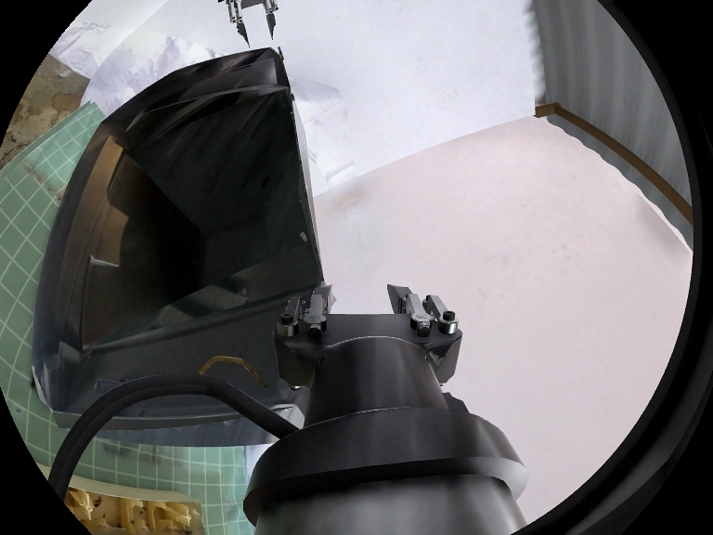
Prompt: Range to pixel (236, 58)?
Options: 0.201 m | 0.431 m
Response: 0.431 m

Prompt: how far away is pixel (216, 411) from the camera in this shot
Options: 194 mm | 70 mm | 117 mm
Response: 194 mm

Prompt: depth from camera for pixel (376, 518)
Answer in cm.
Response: 2.5 cm

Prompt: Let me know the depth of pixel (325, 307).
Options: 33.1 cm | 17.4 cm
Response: 17.4 cm

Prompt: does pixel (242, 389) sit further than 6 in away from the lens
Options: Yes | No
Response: Yes

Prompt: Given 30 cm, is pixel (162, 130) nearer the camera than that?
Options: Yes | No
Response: No

